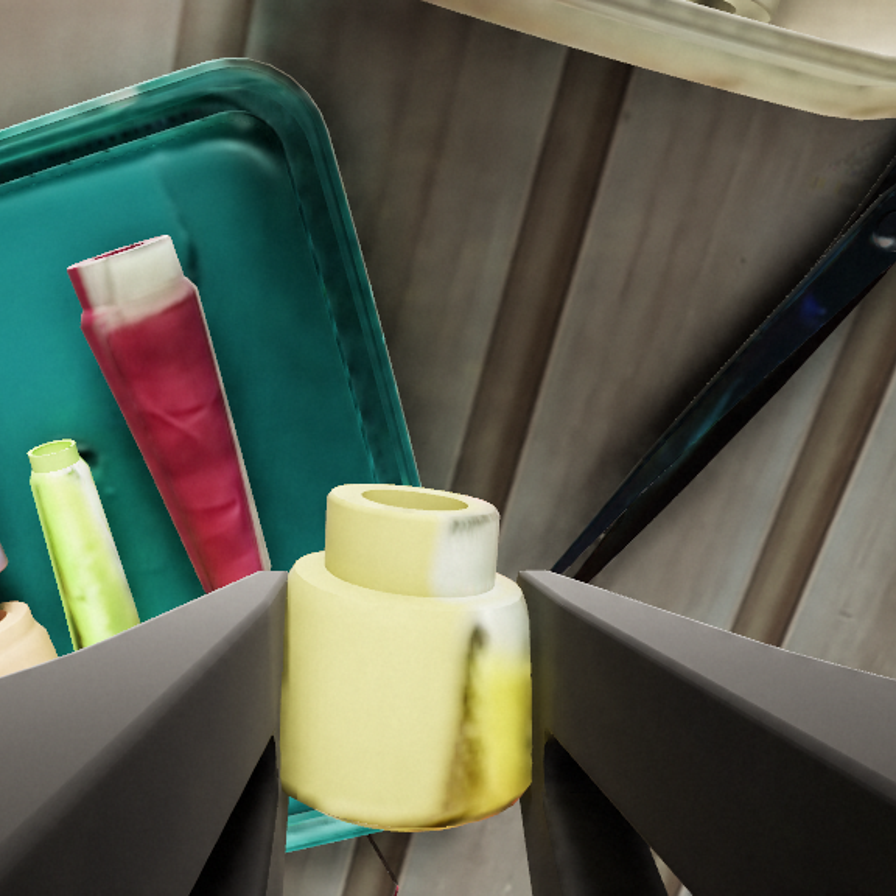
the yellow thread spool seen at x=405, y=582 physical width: 0.7 inches
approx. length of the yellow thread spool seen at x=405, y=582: 1.1 inches
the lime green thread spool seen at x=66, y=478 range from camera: 5.2 inches
